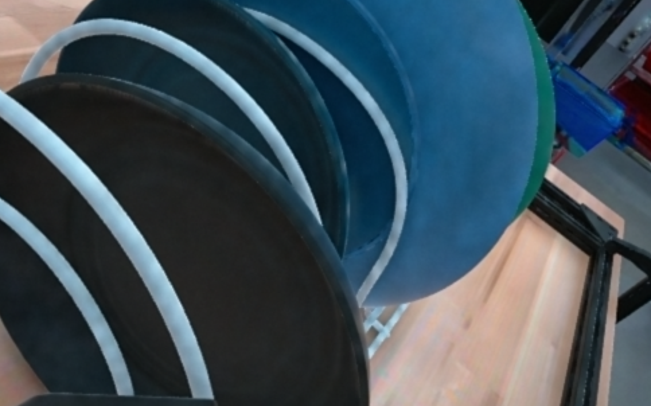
* **closest to lens, pixel x=18, y=264 or the white wire dish rack seen at x=162, y=284:** white wire dish rack seen at x=162, y=284
* **sensor-to-pixel x=467, y=66 distance (cm):** 21.2
* **pixel x=147, y=67 depth (cm):** 28.5
* **pixel x=549, y=241 range from camera (cm):** 60.0
* **estimated 3D distance, pixel x=18, y=264 to pixel x=549, y=241 (cm):** 55.3
* **camera-to-pixel x=179, y=90 distance (cm):** 27.8
